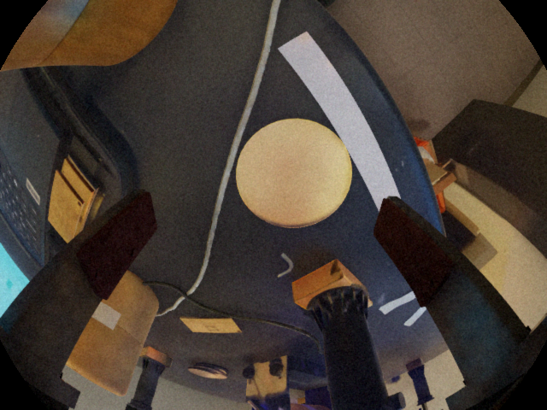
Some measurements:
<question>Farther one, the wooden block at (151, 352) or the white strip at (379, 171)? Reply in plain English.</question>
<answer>Checking the wooden block at (151, 352) against the white strip at (379, 171), the farther from the camera turns out to be the wooden block.</answer>
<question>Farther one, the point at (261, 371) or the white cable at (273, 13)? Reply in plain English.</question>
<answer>Checking the point at (261, 371) against the white cable at (273, 13), the farther from the camera turns out to be the point at (261, 371).</answer>
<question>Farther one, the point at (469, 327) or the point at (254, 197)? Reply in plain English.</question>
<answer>Checking the point at (469, 327) against the point at (254, 197), the farther from the camera turns out to be the point at (254, 197).</answer>
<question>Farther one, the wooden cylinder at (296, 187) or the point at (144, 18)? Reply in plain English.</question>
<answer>Checking the wooden cylinder at (296, 187) against the point at (144, 18), the farther from the camera turns out to be the wooden cylinder at (296, 187).</answer>
